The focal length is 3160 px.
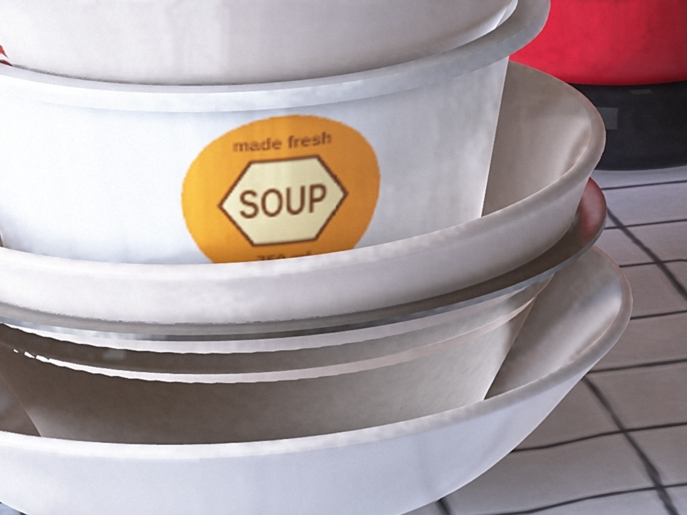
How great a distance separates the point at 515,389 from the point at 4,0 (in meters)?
0.138

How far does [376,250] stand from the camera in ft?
2.189

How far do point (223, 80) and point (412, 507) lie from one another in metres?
0.110

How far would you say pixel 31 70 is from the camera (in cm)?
68.5

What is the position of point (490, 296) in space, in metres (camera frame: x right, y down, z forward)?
(0.032, 0.008, 0.684)

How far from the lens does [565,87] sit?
0.764 meters

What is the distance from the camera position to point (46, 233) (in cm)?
70.4

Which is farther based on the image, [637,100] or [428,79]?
[637,100]

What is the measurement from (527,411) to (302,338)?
0.181ft

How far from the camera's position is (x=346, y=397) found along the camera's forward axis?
27.34 inches

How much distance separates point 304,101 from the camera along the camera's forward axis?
0.663 metres

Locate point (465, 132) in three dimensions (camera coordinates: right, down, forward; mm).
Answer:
(27, -28, 705)

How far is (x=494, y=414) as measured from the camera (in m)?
0.682

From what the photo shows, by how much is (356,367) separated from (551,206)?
56 mm

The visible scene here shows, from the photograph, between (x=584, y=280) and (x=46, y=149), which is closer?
(x=46, y=149)

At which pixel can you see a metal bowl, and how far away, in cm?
(62, 414), 71.4 cm

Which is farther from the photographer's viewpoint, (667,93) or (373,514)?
(667,93)

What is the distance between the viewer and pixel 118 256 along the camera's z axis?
69.4 centimetres
